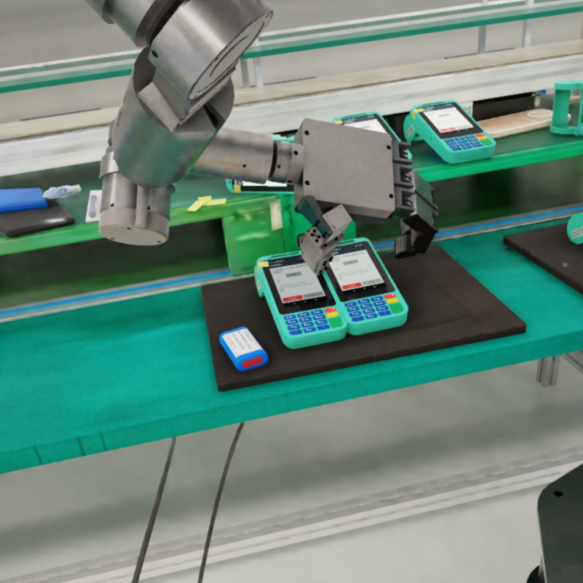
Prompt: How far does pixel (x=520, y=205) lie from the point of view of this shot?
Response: Approximately 1060 mm.

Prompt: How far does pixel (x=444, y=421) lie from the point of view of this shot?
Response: Approximately 1660 mm.

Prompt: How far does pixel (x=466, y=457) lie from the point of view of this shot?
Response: Approximately 1529 mm.

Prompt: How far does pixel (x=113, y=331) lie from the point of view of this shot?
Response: Approximately 798 mm.

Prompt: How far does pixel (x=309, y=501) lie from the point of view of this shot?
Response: Approximately 1444 mm.

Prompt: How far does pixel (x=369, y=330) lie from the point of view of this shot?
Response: Approximately 708 mm.

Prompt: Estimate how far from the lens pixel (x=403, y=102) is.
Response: Approximately 1056 mm.

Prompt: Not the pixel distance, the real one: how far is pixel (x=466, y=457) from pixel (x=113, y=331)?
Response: Approximately 1052 mm.

